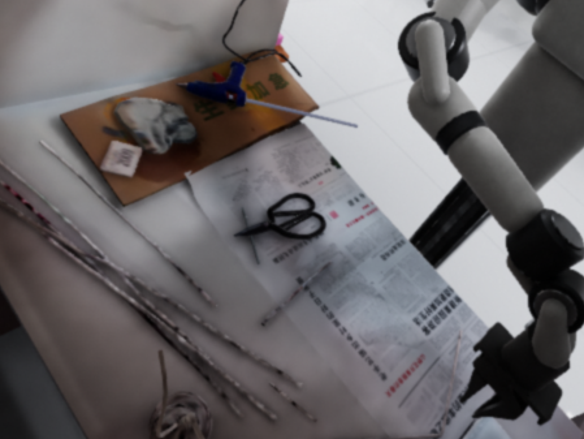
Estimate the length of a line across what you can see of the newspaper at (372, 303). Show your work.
Real span ~ 53.9 cm
Opposite edges: (242, 149), (471, 421)
Span in pixels = sqrt((471 - 242)**2 + (421 - 149)**2) = 356 px
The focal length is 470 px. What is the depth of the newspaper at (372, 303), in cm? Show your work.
Distance from the camera = focal length * real span / span in pixels = 470 * 53.9 / 356 = 71.2 cm
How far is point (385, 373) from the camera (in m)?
0.643
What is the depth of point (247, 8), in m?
0.884
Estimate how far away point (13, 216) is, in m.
0.596
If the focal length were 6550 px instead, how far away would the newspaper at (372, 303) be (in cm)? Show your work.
Distance from the camera = focal length * real span / span in pixels = 6550 * 53.9 / 356 = 991.7 cm
